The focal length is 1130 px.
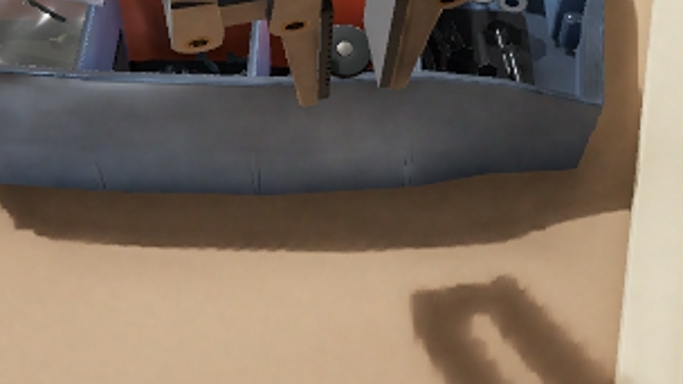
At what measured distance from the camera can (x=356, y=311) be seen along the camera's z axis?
0.349 meters

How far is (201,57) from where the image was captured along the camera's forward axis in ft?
1.300

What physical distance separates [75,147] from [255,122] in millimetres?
57

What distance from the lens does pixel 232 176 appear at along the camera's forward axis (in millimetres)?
368

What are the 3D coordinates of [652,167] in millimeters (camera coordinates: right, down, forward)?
(106, -8, 379)

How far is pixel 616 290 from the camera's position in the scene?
0.355m

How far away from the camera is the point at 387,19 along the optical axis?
0.262 metres

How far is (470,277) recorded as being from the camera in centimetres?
35.7

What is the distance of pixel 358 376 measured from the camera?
0.335 m

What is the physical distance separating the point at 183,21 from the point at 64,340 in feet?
0.501

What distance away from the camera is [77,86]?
0.332 m

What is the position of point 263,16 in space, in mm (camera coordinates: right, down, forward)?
(-16, -36, 236)

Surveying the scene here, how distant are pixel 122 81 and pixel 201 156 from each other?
0.040m

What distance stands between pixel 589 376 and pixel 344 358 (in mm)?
73

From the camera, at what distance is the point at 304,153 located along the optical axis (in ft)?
1.178

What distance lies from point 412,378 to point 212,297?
0.066 meters

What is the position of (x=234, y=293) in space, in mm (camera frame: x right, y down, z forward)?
(-32, 30, 353)
